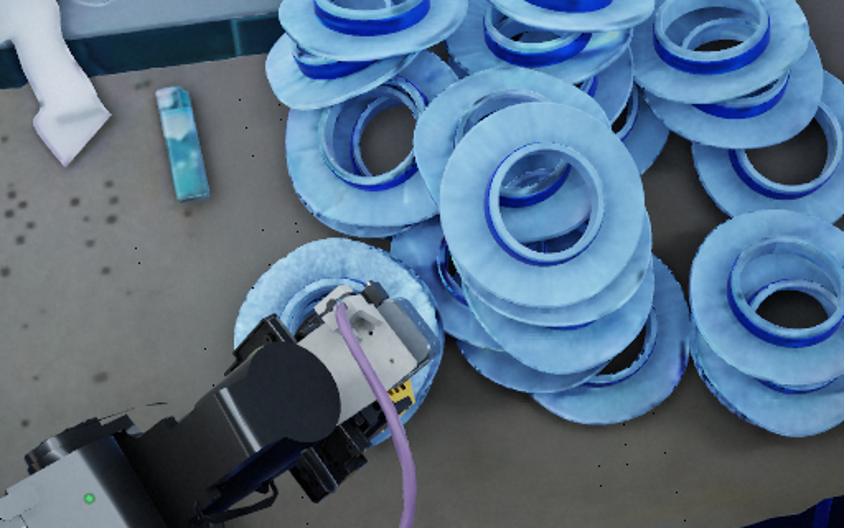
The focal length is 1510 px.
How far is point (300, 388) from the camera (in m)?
0.774
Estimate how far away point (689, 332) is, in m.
1.073
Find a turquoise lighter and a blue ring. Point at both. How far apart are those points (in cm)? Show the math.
Turquoise lighter: at (193, 188), depth ≈ 107.0 cm
Blue ring: at (330, 30), depth ≈ 102.3 cm
Difference in the image plane ≈ 14.5 cm
Depth difference = 107.0 − 102.3 = 4.7 cm
Straight-line distance = √(difference in the image plane² + depth difference²) = √(14.5² + 4.7²) = 15.2 cm
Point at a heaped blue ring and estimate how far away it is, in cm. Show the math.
Position in the image: (612, 164)
Edge pixels: (469, 132), (615, 278)
Span in the image = √((615 − 469)² + (278 − 132)²) = 206 px
True span ≈ 13.4 cm
Distance = focal length × true span ÷ span in the image = 1510 × 13.4 ÷ 206 = 98.2 cm
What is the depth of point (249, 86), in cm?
109.7
